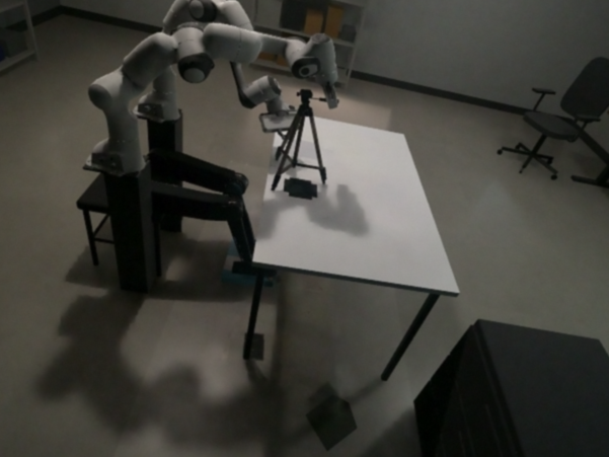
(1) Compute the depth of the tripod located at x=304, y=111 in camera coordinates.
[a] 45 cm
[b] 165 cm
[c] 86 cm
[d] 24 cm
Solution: [b]
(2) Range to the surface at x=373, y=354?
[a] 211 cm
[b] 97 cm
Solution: [a]
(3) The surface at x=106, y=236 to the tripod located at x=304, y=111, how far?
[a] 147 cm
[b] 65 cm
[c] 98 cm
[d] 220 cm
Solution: [a]
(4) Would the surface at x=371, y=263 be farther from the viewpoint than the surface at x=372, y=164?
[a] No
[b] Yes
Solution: [a]
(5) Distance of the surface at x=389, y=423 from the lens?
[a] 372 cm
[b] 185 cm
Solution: [b]
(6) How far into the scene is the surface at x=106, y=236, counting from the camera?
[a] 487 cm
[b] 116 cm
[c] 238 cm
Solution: [c]
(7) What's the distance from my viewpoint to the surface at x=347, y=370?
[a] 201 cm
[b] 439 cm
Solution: [a]
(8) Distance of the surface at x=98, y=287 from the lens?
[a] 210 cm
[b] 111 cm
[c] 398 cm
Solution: [a]
